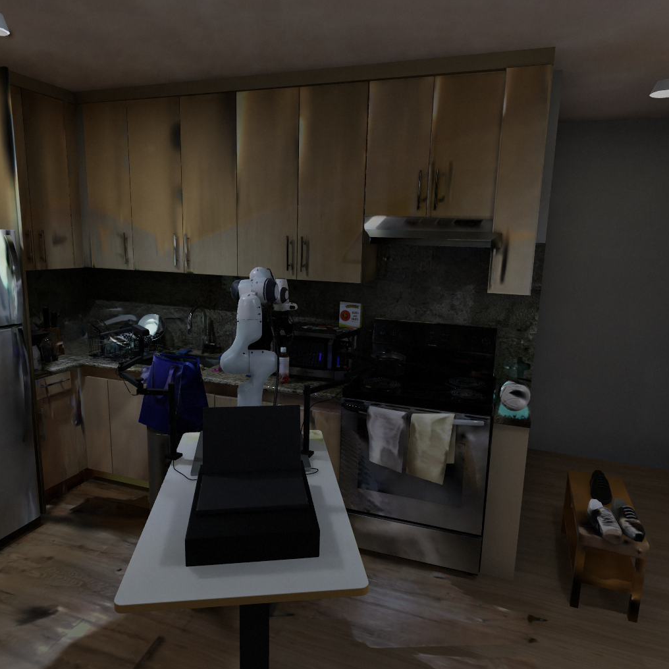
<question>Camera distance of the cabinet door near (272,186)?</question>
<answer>9.7 feet</answer>
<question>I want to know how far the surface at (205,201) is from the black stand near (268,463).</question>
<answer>6.3 feet</answer>
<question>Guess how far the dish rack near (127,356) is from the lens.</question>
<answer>10.7 feet</answer>
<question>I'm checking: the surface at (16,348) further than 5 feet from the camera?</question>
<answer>yep</answer>
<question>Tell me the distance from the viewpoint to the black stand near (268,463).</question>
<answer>5.8 feet</answer>
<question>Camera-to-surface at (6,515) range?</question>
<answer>8.9 feet</answer>
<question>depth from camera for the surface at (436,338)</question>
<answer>9.8 feet</answer>
